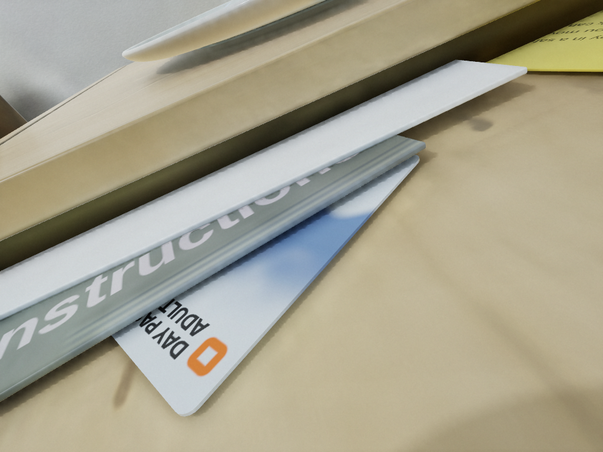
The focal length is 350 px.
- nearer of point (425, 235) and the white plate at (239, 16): point (425, 235)
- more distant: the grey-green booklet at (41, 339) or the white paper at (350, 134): the white paper
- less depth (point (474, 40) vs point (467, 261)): point (467, 261)
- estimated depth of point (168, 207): 0.122 m
